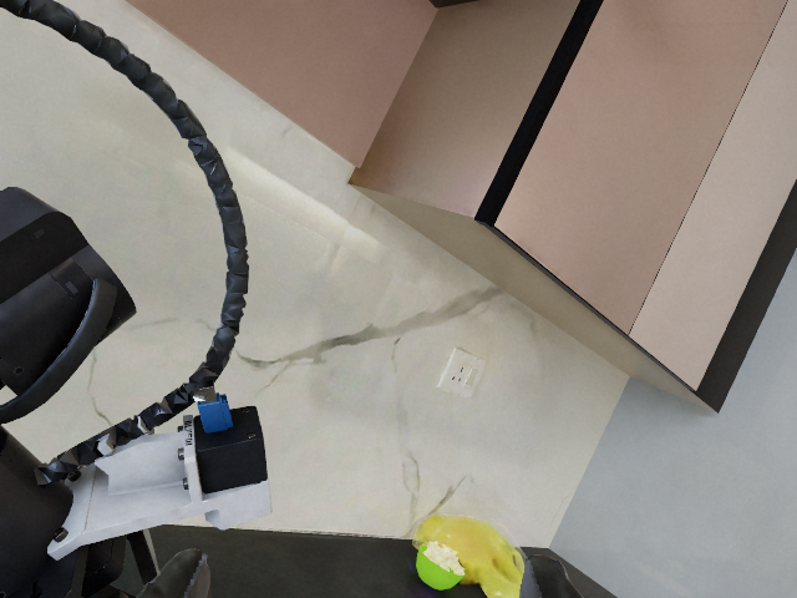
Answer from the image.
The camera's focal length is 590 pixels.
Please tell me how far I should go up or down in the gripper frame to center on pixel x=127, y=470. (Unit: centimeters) Down 10.9 centimeters
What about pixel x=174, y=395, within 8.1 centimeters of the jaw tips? No
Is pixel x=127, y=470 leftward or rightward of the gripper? Left
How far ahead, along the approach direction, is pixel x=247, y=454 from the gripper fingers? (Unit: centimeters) 14.0 centimeters
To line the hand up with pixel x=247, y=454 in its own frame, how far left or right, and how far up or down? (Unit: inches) Left 2.4 inches / down 4.2 inches
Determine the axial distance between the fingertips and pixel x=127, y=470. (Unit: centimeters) 13.5 centimeters
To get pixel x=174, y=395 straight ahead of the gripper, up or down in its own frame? Down
